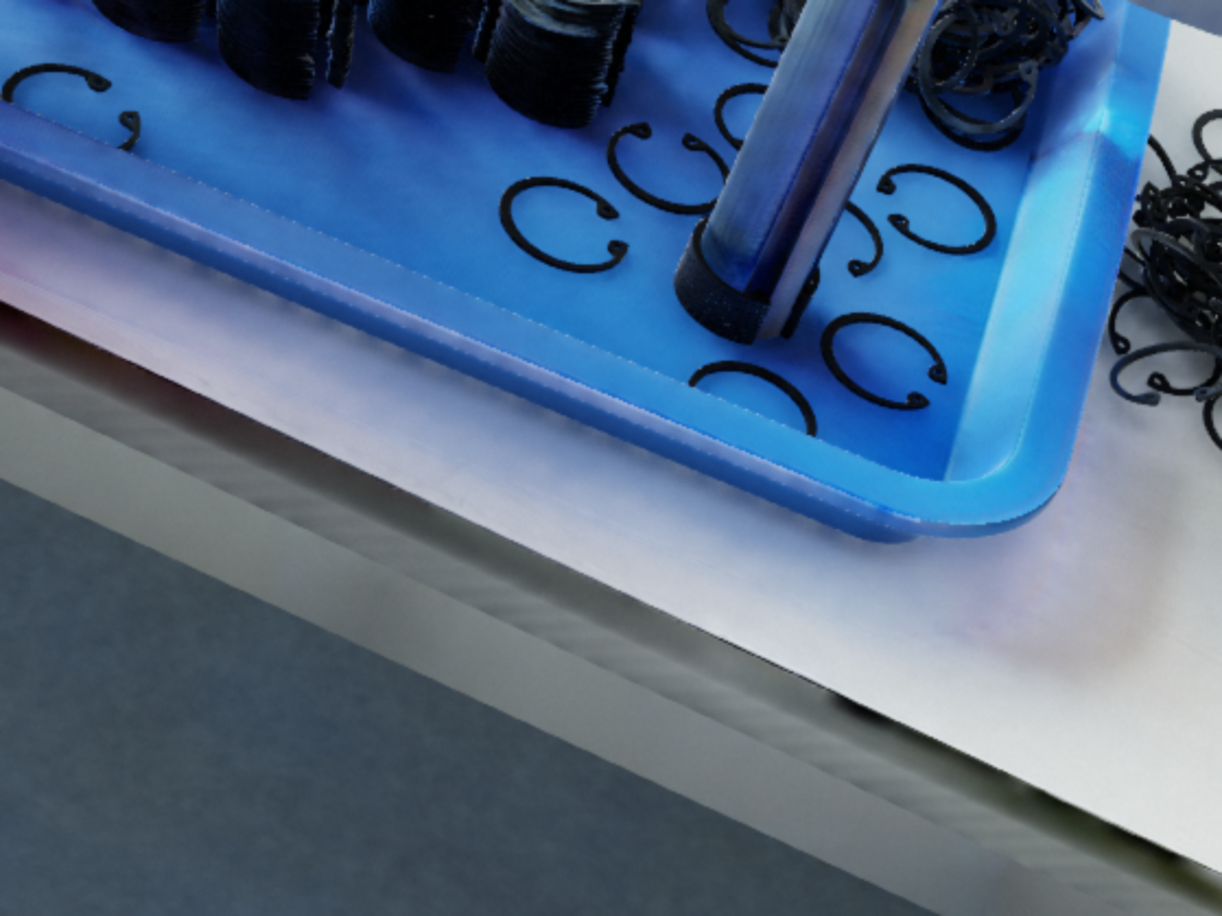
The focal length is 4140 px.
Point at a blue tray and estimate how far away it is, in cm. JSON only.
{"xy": [370, 202], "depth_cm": 108.5}
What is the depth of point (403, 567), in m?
1.03
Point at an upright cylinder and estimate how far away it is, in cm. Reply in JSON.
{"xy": [801, 182], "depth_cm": 107.0}
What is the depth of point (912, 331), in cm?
112.9
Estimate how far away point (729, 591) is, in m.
1.04
